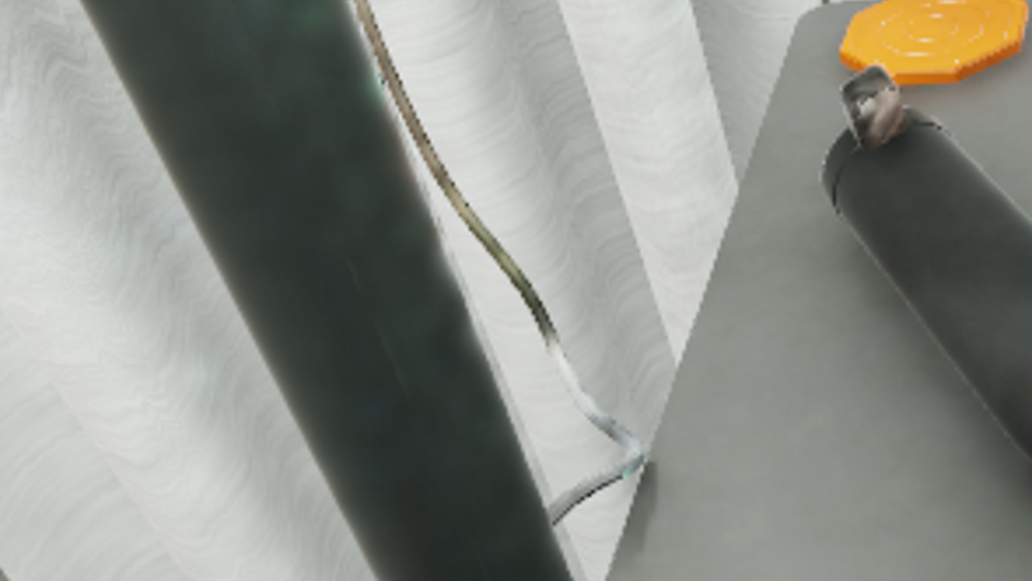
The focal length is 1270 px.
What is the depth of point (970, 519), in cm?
30.7
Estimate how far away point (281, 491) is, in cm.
105.9
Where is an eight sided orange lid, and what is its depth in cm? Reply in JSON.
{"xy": [939, 26], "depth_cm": 47.7}
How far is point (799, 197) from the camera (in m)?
0.43
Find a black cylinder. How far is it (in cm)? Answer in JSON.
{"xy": [946, 222], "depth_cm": 33.6}
